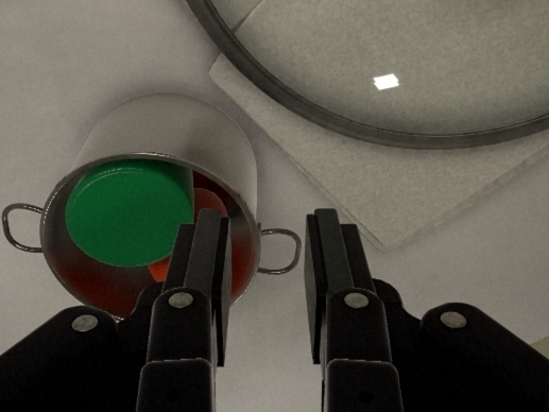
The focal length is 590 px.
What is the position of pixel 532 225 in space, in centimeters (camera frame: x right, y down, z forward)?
(13.9, 1.1, 31.9)

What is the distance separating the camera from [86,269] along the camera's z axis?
0.27 metres

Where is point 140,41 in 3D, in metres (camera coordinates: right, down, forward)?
(-0.059, -0.073, 0.261)

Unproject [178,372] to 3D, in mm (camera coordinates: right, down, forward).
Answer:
(-16, 27, 96)

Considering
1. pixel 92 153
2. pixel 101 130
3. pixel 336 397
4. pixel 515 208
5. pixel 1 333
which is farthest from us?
pixel 1 333

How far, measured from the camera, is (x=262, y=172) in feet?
0.98

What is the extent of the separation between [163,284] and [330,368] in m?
0.05

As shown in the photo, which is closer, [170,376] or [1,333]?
[170,376]

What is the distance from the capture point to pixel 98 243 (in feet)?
0.78

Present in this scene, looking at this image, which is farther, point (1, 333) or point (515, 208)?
point (1, 333)

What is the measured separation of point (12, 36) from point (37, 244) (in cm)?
11.6

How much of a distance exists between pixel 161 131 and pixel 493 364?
6.59 inches

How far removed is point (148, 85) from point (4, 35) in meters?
0.07

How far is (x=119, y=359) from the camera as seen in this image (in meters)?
0.11

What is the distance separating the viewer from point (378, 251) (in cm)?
32.8

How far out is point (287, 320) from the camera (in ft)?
1.17

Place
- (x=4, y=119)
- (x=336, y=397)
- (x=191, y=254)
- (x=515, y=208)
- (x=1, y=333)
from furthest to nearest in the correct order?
(x=1, y=333) → (x=515, y=208) → (x=4, y=119) → (x=191, y=254) → (x=336, y=397)

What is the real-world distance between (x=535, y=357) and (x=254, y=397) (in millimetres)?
313

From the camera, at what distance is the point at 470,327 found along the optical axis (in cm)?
11.4

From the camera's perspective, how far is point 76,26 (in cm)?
25.7

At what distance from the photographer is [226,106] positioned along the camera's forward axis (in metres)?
0.28

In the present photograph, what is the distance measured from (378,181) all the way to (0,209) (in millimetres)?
198

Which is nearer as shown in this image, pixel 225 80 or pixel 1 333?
pixel 225 80
